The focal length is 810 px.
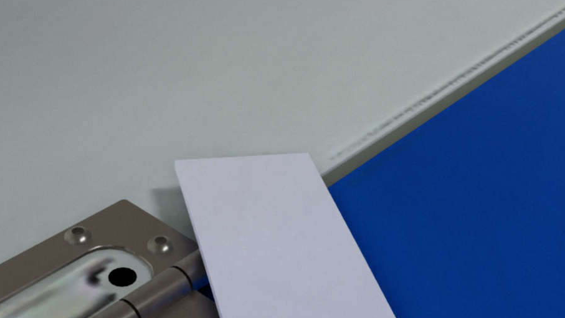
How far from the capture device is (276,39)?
458 mm

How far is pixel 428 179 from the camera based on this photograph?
345 millimetres

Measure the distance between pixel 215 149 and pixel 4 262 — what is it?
0.11 meters

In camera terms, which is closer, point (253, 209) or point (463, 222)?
point (253, 209)

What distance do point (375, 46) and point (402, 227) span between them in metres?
0.17

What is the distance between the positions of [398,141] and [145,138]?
0.375ft

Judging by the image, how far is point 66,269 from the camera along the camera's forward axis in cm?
28.0

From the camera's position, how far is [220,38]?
0.45 metres

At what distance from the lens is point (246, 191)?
29.9 cm

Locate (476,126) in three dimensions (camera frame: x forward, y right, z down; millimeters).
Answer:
(390, 94, -16)

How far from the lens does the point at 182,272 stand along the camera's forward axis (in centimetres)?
26.8

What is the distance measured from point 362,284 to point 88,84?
193 millimetres

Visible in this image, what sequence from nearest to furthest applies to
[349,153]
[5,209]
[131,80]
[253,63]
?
[5,209], [349,153], [131,80], [253,63]

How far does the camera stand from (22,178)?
0.32 meters

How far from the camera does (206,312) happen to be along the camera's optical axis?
0.26 metres

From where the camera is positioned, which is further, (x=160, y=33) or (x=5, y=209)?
(x=160, y=33)

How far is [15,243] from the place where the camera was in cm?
28.9

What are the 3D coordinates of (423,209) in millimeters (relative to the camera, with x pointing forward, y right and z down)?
(327, 57, 20)

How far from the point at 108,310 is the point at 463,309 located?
0.12 metres

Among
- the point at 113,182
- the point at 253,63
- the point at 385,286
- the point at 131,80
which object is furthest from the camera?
the point at 253,63

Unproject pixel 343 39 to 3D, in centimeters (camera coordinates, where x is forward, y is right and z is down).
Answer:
(46.7, 3.5, -6.9)

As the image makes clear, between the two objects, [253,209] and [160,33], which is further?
[160,33]

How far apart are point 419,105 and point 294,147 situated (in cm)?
8.1
